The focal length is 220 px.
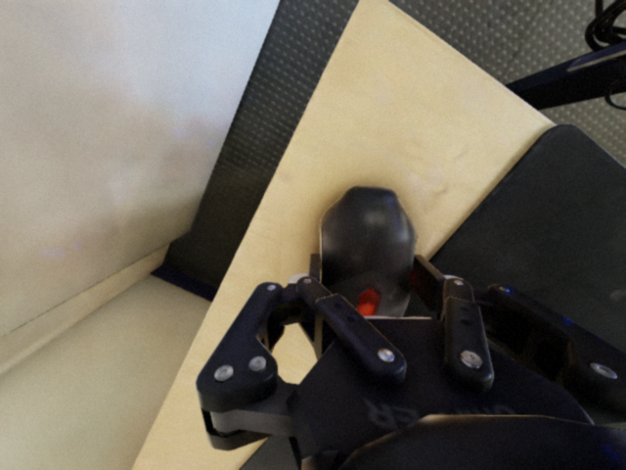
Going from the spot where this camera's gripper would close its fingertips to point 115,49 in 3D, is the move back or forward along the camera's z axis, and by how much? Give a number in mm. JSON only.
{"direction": "forward", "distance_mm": 171}

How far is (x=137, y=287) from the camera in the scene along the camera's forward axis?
87.7 centimetres

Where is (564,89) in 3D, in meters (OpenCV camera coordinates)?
(0.546, -0.315, 0.480)

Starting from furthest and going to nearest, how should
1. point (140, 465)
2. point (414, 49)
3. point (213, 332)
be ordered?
1. point (140, 465)
2. point (213, 332)
3. point (414, 49)

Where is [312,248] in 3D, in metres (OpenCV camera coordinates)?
(0.000, 0.010, 0.175)

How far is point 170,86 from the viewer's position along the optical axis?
474 mm

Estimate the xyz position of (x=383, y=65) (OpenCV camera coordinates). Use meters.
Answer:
(0.043, -0.103, 0.134)

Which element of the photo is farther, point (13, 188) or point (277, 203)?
point (13, 188)

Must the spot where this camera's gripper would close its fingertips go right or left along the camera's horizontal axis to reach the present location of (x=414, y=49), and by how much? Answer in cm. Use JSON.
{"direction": "right", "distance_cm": 2.2}

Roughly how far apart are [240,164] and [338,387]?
3.064 feet

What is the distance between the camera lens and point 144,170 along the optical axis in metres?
0.529

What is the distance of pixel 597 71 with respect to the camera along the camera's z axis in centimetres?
40.9

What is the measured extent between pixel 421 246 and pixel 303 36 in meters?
0.893

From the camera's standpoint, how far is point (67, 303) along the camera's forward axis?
0.596 metres

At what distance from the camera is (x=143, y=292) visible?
2.862 ft

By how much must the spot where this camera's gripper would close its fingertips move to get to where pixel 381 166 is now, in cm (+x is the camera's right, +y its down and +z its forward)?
(1.0, -6.8, -1.5)

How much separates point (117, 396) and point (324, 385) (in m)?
0.825

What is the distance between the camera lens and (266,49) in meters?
0.759

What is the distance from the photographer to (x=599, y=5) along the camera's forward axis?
29.0 centimetres

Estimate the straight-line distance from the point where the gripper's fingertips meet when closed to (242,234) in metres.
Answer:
0.891

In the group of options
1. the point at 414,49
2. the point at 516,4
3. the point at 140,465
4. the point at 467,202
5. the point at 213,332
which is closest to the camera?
the point at 414,49

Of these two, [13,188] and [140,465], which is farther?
[13,188]

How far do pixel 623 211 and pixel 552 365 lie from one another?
152mm

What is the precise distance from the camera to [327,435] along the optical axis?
0.177 feet

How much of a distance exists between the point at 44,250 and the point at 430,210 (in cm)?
61.6

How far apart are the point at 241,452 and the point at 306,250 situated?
10.90 inches

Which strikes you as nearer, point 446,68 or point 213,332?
point 446,68
